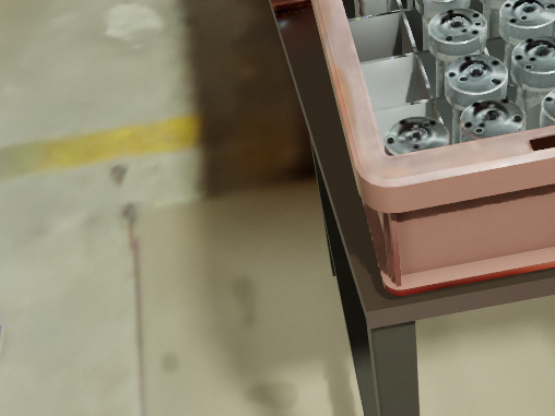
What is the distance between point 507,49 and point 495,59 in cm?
5.1

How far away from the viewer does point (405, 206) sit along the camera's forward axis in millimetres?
455

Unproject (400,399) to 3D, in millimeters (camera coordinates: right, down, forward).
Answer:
(90, 140, 669)

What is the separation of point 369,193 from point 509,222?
97 millimetres

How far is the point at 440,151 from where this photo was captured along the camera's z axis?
1.480 feet

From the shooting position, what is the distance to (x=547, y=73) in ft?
1.710

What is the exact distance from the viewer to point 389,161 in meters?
0.452

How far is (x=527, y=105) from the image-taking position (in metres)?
0.551

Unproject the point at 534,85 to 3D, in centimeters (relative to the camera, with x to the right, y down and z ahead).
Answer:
(15.0, -7.1, 53.0)

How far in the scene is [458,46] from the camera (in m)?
0.552

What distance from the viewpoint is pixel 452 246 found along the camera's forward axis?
0.514 meters

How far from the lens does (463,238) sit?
510 mm

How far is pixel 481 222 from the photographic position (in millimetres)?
500

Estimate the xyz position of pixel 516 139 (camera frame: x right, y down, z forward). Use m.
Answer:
(0.118, -0.034, 0.449)
